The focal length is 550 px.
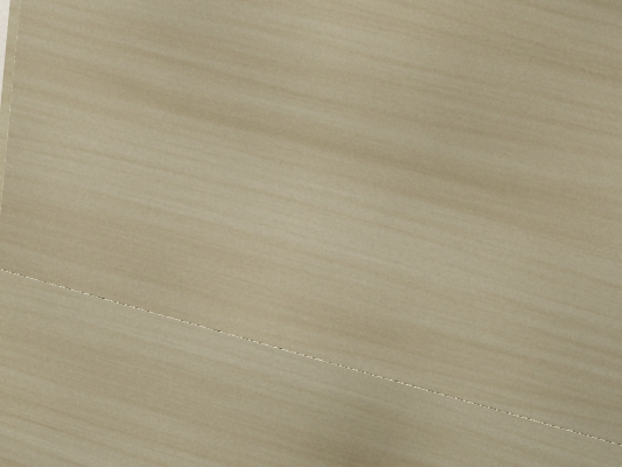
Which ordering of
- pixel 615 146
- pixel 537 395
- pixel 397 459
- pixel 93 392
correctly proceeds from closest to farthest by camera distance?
pixel 615 146 → pixel 537 395 → pixel 397 459 → pixel 93 392

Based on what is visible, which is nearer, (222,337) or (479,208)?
(479,208)

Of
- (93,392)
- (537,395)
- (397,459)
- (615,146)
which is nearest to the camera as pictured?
(615,146)

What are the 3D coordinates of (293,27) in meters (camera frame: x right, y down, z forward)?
(-0.010, -0.117, 0.310)

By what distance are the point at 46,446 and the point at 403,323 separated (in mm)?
272

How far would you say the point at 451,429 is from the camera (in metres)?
0.343

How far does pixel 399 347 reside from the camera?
0.338 metres

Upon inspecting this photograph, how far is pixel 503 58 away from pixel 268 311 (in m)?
0.203

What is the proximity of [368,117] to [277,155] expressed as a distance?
0.059m

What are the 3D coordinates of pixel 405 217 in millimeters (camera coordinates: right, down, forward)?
(56, -9, 321)

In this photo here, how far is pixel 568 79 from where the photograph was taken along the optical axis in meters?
0.290

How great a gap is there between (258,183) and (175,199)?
0.054 metres

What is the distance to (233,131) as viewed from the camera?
0.328 metres

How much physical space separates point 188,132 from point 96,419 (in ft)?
0.696

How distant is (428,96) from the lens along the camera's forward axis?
1.000 feet

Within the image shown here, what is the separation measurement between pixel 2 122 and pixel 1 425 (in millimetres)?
215

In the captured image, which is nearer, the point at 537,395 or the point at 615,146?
the point at 615,146

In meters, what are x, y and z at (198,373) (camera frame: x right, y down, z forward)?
(-0.074, 0.093, 0.366)

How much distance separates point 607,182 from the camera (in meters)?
0.297

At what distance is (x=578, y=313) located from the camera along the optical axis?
1.032ft

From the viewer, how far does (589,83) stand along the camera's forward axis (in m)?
0.289

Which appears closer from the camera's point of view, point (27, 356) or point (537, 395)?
point (537, 395)

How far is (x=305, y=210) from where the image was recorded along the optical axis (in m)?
0.331
